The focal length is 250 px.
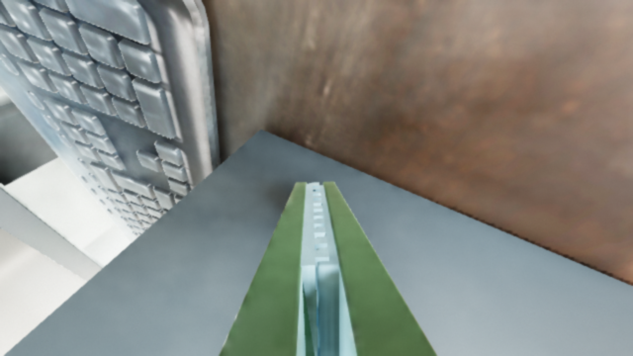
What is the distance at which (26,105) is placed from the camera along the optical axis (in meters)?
0.176

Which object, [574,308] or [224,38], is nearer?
[574,308]

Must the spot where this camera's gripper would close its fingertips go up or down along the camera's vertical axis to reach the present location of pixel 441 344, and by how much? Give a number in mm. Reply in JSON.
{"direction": "down", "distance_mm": 36}

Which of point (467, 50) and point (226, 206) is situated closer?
point (467, 50)

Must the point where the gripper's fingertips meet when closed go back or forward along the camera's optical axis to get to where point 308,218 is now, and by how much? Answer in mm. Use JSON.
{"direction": "back", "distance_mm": 31}

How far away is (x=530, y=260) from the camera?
0.313 feet

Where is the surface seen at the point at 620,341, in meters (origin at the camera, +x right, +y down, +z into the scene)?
(0.096, 0.052, 0.080)

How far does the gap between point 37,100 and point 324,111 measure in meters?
0.197

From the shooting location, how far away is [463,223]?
0.104 meters

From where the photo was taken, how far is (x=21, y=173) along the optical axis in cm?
22.1

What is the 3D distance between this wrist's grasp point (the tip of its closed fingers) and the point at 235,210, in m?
0.035

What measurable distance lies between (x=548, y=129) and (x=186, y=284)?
120 mm

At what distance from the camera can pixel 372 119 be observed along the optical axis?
102 millimetres

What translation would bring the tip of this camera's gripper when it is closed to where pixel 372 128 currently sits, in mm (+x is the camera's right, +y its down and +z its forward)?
(23, -34, 24)

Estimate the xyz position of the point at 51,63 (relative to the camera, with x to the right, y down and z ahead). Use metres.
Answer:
(-0.140, -0.061, 0.134)

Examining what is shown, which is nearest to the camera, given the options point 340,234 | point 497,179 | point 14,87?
point 340,234

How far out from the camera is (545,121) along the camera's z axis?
76 mm

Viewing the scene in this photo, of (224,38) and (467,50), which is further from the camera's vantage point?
(224,38)

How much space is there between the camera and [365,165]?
0.393ft

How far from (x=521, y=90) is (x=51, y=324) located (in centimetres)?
14.6

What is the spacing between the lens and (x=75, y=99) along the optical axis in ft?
0.494

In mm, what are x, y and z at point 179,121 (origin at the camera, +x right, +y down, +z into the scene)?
(-78, -32, 143)

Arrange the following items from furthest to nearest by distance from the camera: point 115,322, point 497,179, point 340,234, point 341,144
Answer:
point 341,144, point 497,179, point 115,322, point 340,234

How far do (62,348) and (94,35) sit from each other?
122mm

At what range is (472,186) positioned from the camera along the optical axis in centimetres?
10.1

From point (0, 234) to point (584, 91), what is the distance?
345 millimetres
